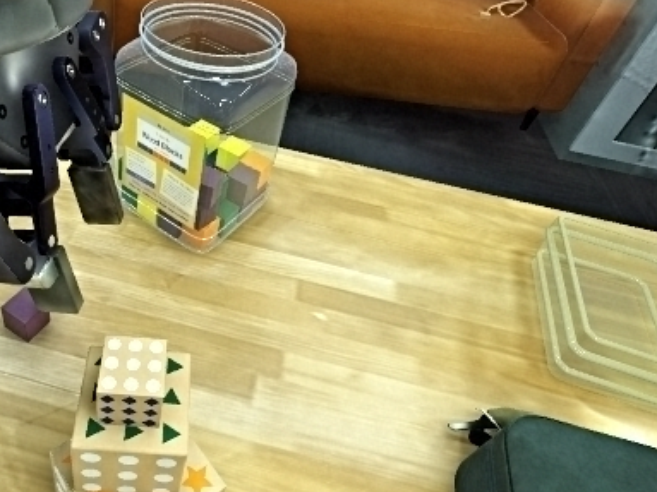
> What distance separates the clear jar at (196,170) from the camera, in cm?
about 42.4 cm
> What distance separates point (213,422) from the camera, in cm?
about 38.9 cm
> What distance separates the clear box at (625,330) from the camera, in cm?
about 49.2 cm
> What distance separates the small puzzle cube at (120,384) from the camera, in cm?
about 22.6 cm
